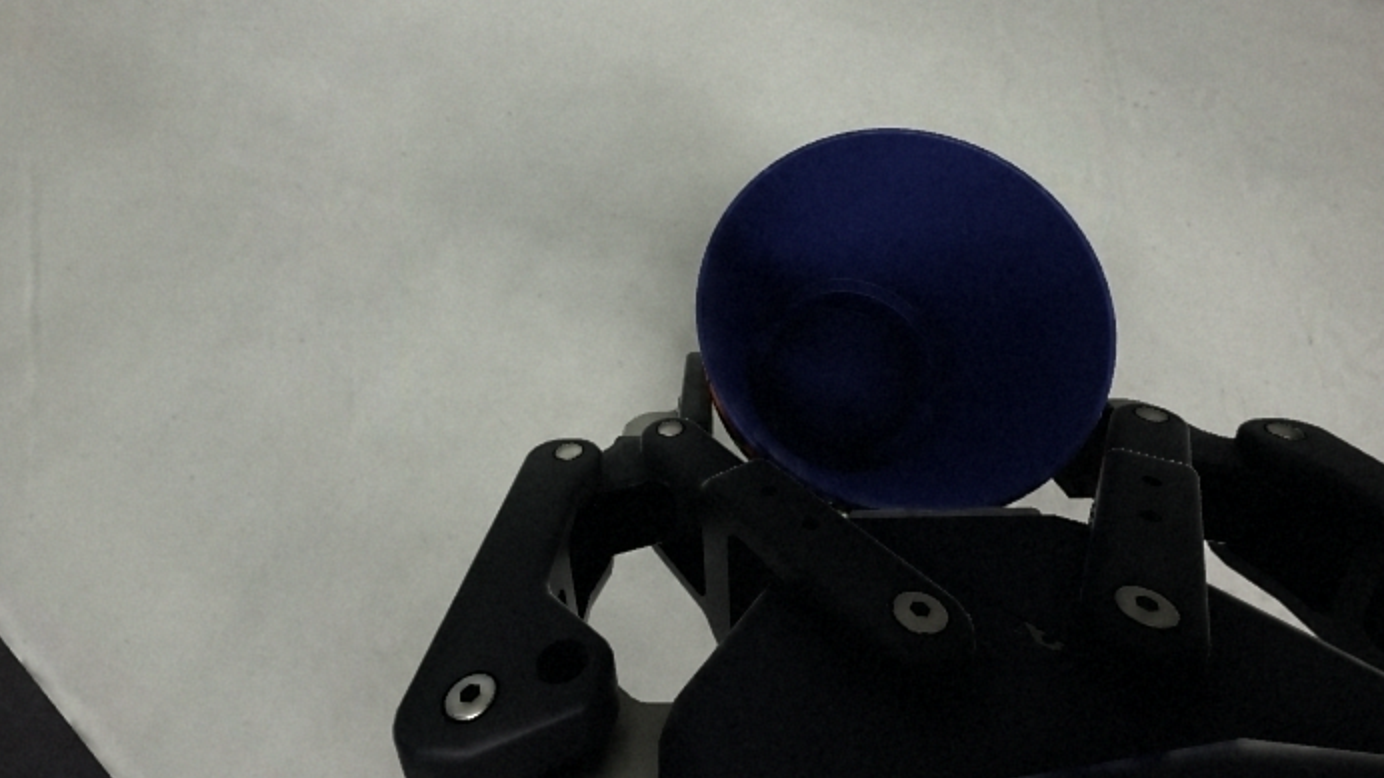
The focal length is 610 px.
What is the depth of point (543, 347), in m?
0.257
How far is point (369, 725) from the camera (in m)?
0.216
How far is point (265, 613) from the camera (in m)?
0.230
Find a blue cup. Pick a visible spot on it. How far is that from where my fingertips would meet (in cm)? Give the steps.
Where the fingertips would meet: pixel (849, 365), depth ≈ 16.9 cm
Blue cup: pixel (929, 297), depth ≈ 16.8 cm
Forward = object depth - fingertip depth = 16.8 - 16.9 = -0.1 cm
Right of the fingertips ≈ 2.3 cm
Down from the fingertips ≈ -1.9 cm
Total distance = sqrt(forward^2 + right^2 + down^2) = sqrt((-0.1)^2 + 2.3^2 + (-1.9)^2) = 3.0 cm
